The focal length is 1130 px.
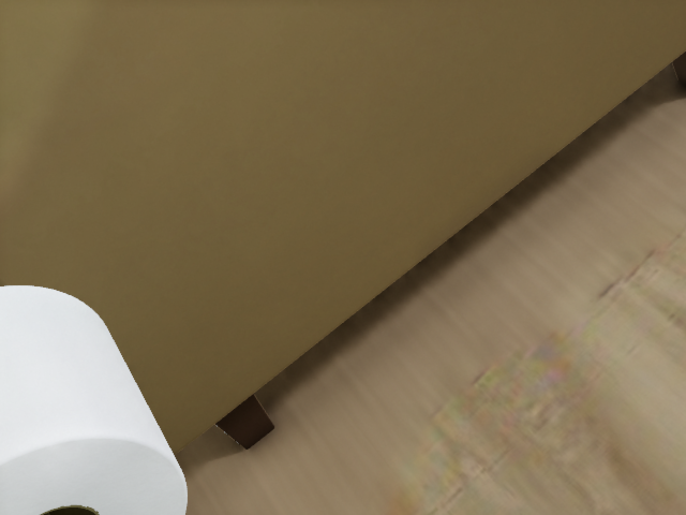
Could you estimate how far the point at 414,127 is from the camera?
90.0cm

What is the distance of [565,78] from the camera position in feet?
3.15

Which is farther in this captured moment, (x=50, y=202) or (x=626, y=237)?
(x=626, y=237)

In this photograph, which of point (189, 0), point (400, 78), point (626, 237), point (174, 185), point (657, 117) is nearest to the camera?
point (189, 0)

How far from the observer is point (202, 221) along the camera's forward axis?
84.1 cm

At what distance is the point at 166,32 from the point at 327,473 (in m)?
0.46

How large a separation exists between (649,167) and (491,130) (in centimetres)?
23.3

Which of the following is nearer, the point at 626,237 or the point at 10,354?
the point at 10,354

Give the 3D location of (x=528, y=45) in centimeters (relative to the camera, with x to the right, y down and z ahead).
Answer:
(15.1, -17.2, 91.6)

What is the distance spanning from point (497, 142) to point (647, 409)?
258mm

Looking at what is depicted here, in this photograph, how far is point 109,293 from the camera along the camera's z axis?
0.83 m

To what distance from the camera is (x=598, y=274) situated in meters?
1.05

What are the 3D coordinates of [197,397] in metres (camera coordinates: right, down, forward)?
(-0.121, 0.117, 0.941)

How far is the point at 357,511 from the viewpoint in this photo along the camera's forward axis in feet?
3.25

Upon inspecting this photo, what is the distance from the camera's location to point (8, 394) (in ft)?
1.50

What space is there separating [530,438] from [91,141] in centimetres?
45.8

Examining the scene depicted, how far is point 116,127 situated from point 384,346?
419 millimetres

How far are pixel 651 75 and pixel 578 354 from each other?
25.9cm

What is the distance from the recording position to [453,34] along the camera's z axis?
869 millimetres

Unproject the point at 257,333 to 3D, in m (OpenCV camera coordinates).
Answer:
(-0.071, 0.063, 0.936)

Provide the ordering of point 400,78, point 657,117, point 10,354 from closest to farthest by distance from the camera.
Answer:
point 10,354
point 400,78
point 657,117

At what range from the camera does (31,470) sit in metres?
0.44

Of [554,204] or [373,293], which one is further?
[554,204]
